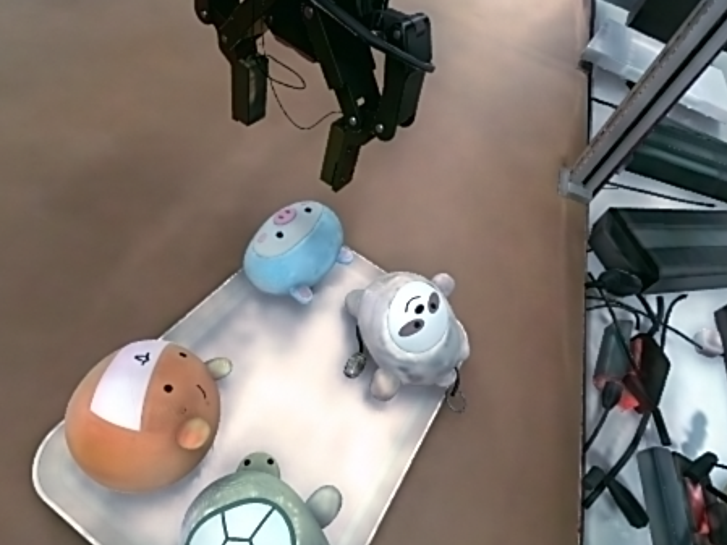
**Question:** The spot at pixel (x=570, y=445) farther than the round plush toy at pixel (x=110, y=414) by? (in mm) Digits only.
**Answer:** 148

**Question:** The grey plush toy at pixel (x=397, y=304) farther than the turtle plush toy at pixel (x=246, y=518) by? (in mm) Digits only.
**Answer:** 109

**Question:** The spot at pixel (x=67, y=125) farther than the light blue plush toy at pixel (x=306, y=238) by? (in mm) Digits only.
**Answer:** 109

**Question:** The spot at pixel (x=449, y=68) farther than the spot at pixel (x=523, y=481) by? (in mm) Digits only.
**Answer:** 444

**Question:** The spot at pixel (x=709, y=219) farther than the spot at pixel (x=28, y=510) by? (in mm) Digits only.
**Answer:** 355

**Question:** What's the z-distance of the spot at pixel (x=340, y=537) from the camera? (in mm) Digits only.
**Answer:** 291

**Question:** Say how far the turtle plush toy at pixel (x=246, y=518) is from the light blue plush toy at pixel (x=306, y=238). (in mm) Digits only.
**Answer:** 219

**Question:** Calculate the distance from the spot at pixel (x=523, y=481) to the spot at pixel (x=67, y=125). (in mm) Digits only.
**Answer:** 597

